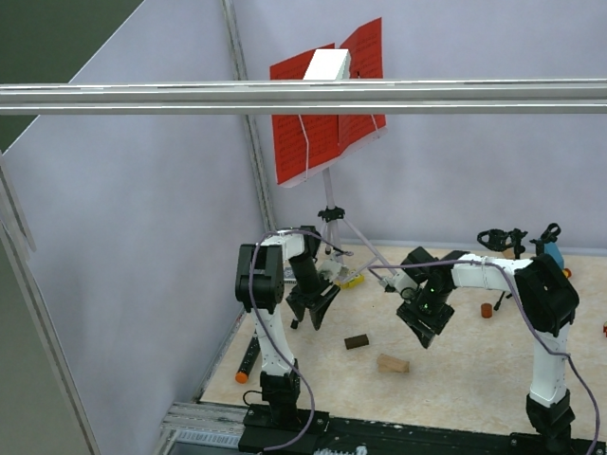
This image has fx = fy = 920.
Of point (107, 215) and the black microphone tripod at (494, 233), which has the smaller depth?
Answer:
point (107, 215)
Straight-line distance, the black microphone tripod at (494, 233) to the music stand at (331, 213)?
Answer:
0.43 meters
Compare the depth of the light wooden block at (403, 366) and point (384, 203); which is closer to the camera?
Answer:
the light wooden block at (403, 366)
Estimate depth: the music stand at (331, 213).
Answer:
2.43 meters
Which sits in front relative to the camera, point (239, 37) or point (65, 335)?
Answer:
point (65, 335)
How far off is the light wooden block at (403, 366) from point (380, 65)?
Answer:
0.76 meters
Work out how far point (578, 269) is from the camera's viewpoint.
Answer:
2.52 meters
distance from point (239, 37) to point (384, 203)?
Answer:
0.64 meters
